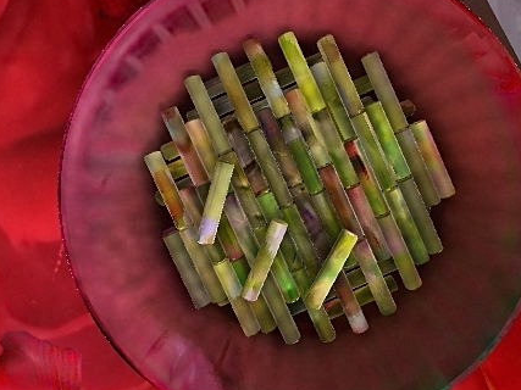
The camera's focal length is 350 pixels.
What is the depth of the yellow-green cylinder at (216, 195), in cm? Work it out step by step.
Real size ~ 3.7 cm
Edge pixels: (203, 244), (226, 160)
Size in the image = sqrt((226 - 203)**2 + (244 - 160)**2) = 87 px
Depth = focal length * real size / size in the image = 350 * 3.7 / 87 = 14.9 cm
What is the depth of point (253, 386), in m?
0.140
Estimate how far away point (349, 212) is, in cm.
15.5
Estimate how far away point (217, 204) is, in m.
0.147
